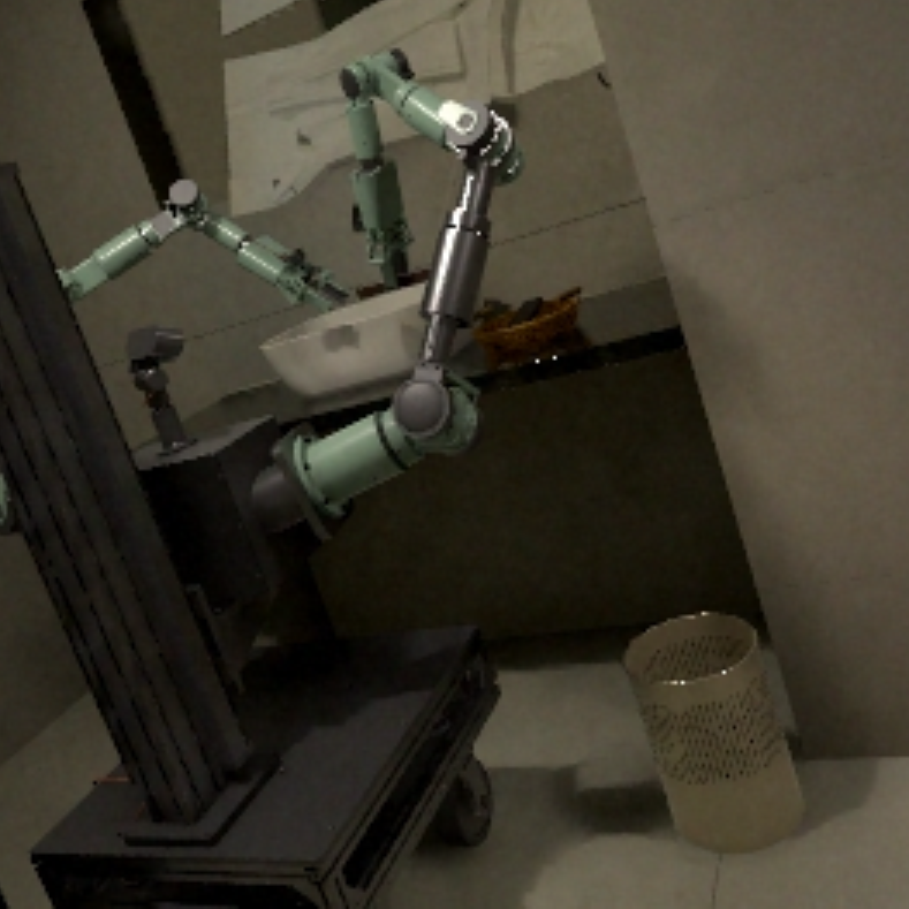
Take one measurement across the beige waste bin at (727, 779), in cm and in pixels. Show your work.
Real size ≈ 19.1 cm
Edges: (653, 752), (777, 717)
Size in the image = √((777 − 653)² + (752 − 717)²) = 129 px
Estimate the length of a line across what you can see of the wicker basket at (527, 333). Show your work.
Real size ≈ 19.0 cm
Edges: (481, 343), (580, 305)
Size in the image = √((580 − 481)² + (343 − 305)²) = 106 px
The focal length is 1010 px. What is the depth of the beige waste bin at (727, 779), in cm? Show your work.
Depth = focal length × real size ÷ size in the image = 1010 × 19.1 ÷ 129 = 149.5 cm
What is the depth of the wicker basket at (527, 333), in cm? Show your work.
Depth = focal length × real size ÷ size in the image = 1010 × 19.0 ÷ 106 = 181.0 cm
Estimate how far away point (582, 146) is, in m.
2.029
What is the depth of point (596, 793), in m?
1.782
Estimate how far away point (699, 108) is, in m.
1.421
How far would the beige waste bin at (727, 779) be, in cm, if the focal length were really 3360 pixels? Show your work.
Depth = focal length × real size ÷ size in the image = 3360 × 19.1 ÷ 129 = 497.5 cm
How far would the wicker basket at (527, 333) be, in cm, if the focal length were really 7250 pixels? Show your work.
Depth = focal length × real size ÷ size in the image = 7250 × 19.0 ÷ 106 = 1299.5 cm
